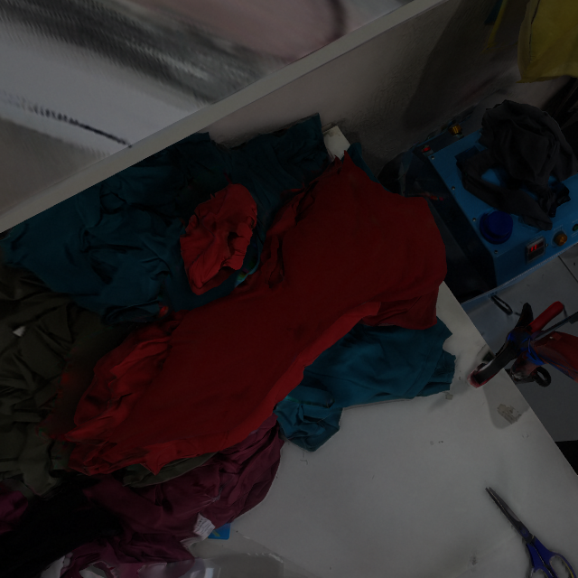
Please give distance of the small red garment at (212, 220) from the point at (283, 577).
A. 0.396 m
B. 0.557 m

B.

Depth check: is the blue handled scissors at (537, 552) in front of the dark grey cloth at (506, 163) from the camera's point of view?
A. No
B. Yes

B.

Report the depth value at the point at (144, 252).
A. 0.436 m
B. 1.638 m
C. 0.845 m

C.

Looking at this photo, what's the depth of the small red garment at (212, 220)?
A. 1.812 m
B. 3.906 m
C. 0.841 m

C.

